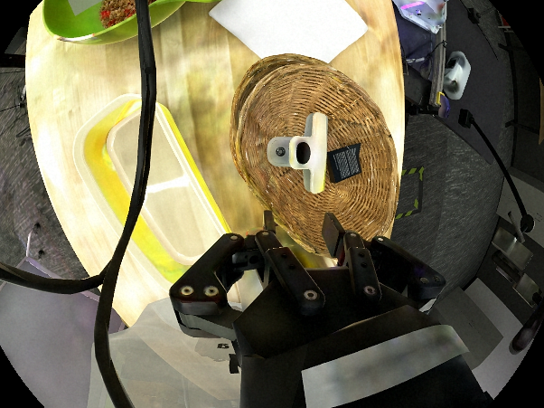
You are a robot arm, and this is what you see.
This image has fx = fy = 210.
> Which sits in front relative to the camera, the surface at (260,106) or the small black packet located at (346,166)?
[A] the small black packet located at (346,166)
[B] the surface at (260,106)
B
> i need the depth for the surface at (365,96)
[A] 1.8 inches
[B] 7.0 inches
[C] 13.9 inches
[D] 3.6 inches
B
> Calculate the distance from the wicker basket located at (264,94) to the small black packet located at (346,166).
[A] 2.1 inches
[B] 3.3 inches
[C] 5.3 inches
C
> Depth to the surface at (290,256), please.
[A] 6.0 inches
[B] 3.8 inches
B
> The white bag clip located at (312,155) — depth?
[A] 12.9 inches
[B] 7.8 inches
B
> How far away does the wicker basket located at (264,94) sit from the point where this was shot?
[A] 50.3 inches
[B] 12.9 inches
[C] 25.5 inches
[D] 6.5 inches
D
